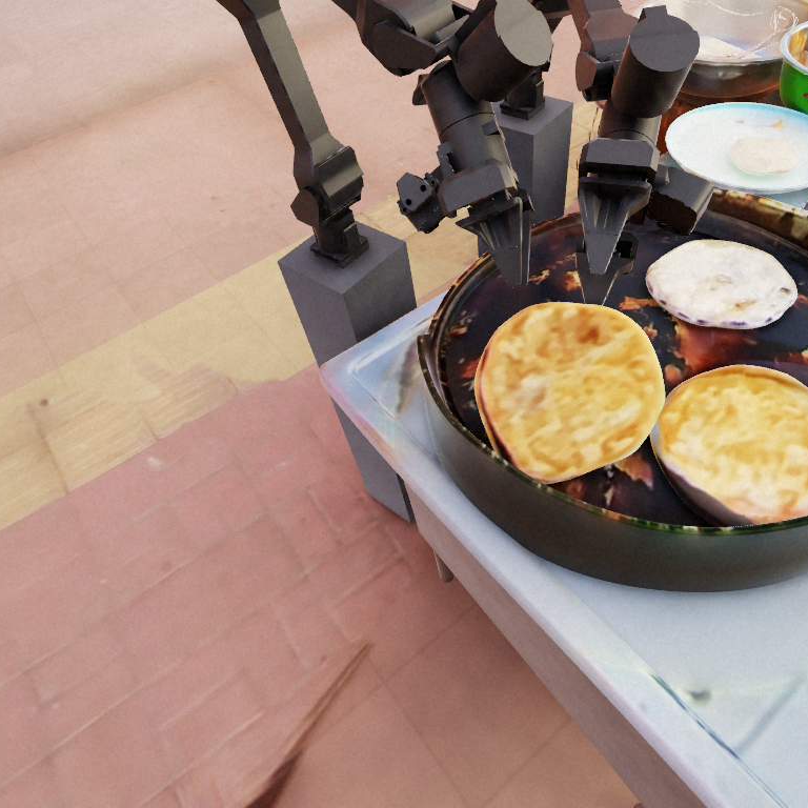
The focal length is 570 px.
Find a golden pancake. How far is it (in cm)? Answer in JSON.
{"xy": [556, 400], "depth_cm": 56.5}
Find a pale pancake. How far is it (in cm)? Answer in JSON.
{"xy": [713, 296], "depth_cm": 70.6}
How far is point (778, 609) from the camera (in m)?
0.514
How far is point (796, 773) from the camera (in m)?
0.435
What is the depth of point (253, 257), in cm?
207.7
